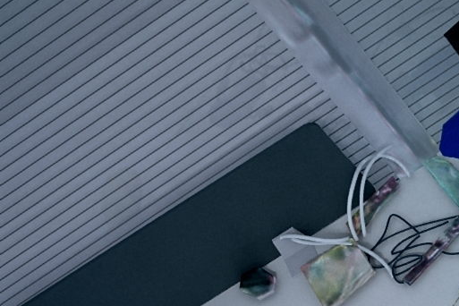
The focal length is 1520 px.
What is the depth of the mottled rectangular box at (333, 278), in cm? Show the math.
Actual size ≈ 10.0 cm
Endpoints: (314, 290), (367, 258)
Size in the image = √((367 − 314)² + (290 − 258)²) = 62 px
Distance from the camera = focal length × actual size ÷ size in the image = 1520 × 10.0 ÷ 62 = 245.2 cm
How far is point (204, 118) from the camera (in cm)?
223.4
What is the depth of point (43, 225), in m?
2.275
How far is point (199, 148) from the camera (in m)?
2.278
